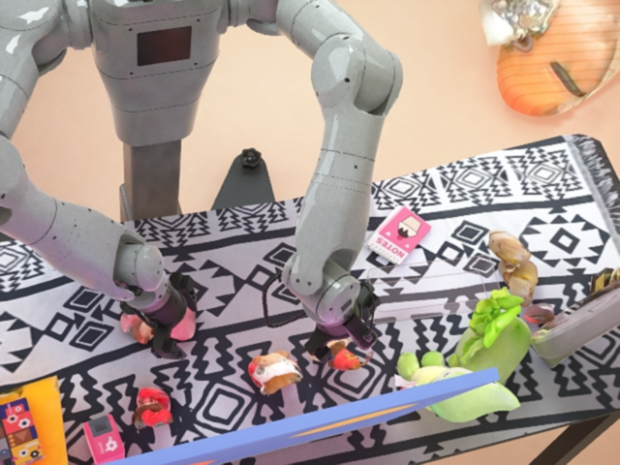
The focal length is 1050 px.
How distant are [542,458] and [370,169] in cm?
128.7

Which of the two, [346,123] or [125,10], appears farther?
[125,10]

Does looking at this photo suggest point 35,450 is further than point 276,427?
Yes

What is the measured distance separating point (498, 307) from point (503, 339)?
0.066 metres

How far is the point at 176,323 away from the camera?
1828mm

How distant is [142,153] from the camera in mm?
2011

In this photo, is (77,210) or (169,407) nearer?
(77,210)

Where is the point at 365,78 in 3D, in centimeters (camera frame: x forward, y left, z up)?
(151.2, -8.0, 22.1)

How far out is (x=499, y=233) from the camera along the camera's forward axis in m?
2.114

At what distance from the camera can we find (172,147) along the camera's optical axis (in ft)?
6.638

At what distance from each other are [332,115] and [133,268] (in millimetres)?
415

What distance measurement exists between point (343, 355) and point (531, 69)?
168.2 centimetres

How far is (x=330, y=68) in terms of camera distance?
152.2 cm

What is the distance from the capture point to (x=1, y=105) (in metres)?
1.517

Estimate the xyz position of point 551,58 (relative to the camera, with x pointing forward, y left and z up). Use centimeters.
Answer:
(331.3, -76.1, 54.8)

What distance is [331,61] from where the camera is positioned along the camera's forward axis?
152.3 centimetres

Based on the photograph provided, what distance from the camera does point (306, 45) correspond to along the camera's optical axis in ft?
5.272

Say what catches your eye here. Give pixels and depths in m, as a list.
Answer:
- blue rectangular panel (381, 405): 1.362 m
- green cabbage plush (482, 351): 1.939 m
- glossy tan lumpy figurine (512, 264): 2.122 m
- pink pencil sharpener (109, 440): 1.821 m
- round clock (568, 326): 1.902 m
